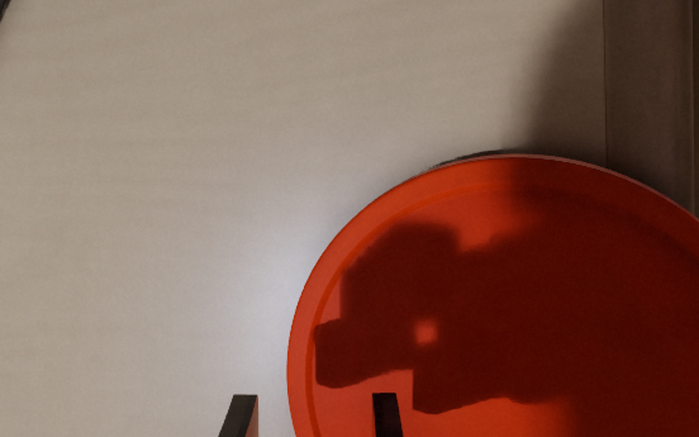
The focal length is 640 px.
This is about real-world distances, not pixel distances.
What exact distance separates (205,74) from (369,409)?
0.442ft

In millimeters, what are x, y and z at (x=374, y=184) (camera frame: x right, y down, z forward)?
(9, -12, 220)

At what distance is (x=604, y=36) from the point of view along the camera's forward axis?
19.1cm

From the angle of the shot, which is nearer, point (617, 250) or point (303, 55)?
point (617, 250)

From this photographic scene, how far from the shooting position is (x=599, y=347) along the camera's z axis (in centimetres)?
19.6

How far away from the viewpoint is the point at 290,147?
8.98 inches

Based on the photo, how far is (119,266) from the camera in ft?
0.85

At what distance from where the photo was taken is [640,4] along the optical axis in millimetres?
187

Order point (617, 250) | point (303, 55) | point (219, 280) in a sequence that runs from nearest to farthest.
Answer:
1. point (617, 250)
2. point (303, 55)
3. point (219, 280)

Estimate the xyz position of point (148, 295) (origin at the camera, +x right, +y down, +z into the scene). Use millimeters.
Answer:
(-81, 31, 256)

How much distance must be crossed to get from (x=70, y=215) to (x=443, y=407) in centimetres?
16.8

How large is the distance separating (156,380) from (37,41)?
0.483 ft

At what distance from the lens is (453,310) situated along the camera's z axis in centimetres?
20.9

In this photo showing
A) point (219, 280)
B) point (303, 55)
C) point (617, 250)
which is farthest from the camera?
point (219, 280)

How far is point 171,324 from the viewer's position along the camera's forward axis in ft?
0.84

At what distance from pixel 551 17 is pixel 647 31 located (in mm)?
28

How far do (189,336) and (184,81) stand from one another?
9.9 cm

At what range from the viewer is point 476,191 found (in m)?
0.20

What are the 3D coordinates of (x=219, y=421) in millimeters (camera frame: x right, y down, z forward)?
(-51, 79, 253)

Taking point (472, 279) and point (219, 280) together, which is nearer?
point (472, 279)

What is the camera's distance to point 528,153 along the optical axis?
0.20 m

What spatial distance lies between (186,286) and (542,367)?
0.441 ft
